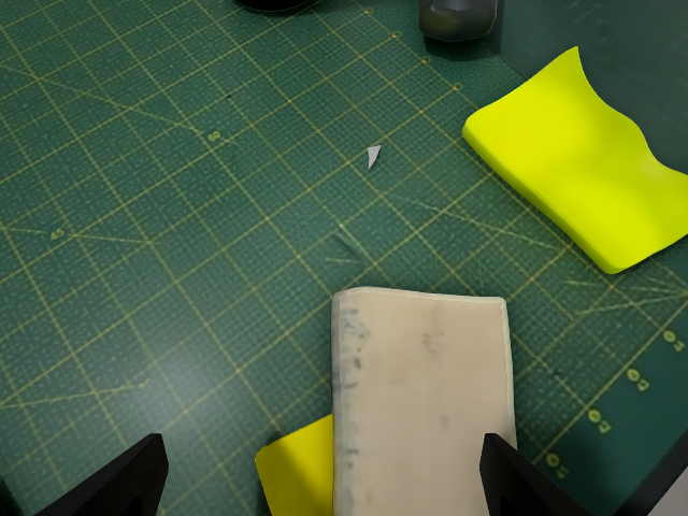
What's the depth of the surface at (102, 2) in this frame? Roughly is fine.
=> 25cm
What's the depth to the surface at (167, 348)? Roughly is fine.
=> 17cm
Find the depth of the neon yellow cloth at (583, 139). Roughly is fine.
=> 20cm
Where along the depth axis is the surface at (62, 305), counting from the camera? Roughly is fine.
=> 18cm
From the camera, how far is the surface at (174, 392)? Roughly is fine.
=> 17cm
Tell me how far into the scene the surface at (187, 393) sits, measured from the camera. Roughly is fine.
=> 17cm
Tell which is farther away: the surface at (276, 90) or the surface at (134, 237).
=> the surface at (276, 90)
